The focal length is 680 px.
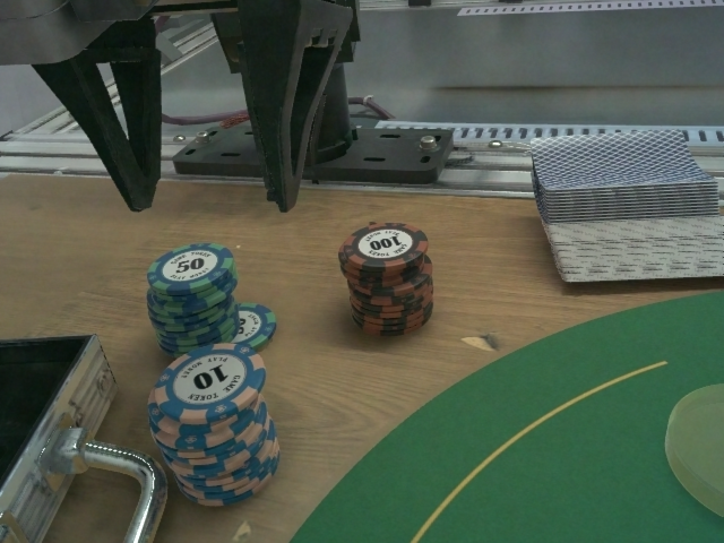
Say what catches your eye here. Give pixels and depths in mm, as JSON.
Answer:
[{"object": "blue pink poker chip", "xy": [187, 399], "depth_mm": 236}, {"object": "blue green poker chip", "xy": [212, 263], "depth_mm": 312}, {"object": "black red poker chip", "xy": [384, 327], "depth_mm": 312}, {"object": "playing cards", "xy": [663, 147], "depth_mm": 367}]

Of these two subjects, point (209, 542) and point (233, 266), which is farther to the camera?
point (233, 266)

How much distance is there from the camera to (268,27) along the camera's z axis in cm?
21.2

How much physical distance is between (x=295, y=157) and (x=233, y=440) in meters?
0.107

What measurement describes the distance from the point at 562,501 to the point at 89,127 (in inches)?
8.42

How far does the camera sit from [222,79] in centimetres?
71.4

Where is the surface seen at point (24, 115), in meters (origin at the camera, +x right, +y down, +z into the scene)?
(-0.319, -0.147, 0.641)

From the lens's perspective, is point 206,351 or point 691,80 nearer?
point 206,351

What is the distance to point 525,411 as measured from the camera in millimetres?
264

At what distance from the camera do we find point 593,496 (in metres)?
0.229

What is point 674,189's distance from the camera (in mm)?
329

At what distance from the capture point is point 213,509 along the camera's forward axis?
0.801 feet

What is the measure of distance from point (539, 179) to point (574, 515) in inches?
7.31

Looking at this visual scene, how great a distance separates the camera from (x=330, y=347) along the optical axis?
314 millimetres

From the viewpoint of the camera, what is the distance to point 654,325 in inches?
11.76

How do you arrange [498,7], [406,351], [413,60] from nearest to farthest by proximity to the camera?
[406,351]
[413,60]
[498,7]

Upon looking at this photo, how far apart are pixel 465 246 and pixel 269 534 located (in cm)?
19.8

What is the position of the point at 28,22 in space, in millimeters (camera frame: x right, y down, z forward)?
(-80, -60, 164)
